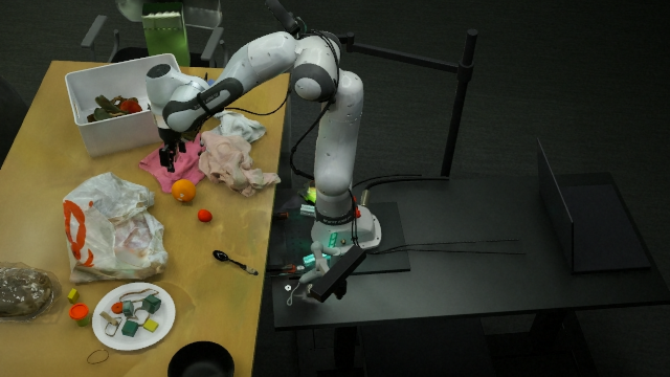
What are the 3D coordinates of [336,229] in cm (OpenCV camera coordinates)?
(0.5, 12.7, 236.9)

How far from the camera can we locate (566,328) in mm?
3097

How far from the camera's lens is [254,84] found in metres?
2.033

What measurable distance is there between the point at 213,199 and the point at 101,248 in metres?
0.422

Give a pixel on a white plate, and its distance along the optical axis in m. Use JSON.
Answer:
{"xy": [141, 334], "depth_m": 2.131}

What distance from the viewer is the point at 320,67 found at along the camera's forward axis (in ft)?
6.335

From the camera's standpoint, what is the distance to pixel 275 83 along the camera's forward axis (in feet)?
9.490

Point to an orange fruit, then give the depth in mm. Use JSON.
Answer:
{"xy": [183, 187], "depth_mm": 2420}

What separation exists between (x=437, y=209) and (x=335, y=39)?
806 millimetres

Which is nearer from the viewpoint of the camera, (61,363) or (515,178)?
(61,363)

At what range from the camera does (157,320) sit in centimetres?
216.3

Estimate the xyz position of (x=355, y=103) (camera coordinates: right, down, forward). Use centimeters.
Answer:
(5.4, -22.4, 202.8)

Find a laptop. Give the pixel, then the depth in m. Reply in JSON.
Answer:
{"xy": [588, 227], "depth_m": 2.535}

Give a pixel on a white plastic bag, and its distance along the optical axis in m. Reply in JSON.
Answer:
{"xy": [123, 246], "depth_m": 2.338}

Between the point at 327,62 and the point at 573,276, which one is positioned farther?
the point at 573,276

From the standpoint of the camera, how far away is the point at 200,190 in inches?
98.84

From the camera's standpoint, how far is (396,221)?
8.312 ft

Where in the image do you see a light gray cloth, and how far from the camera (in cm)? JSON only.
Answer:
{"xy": [252, 130], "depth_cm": 264.8}

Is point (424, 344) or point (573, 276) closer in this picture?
point (573, 276)

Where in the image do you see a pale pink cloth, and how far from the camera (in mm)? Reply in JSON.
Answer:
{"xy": [223, 167], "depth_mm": 2471}

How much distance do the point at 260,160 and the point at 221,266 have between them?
45.7 cm

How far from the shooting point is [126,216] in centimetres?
241.8

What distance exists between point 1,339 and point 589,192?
6.249 ft
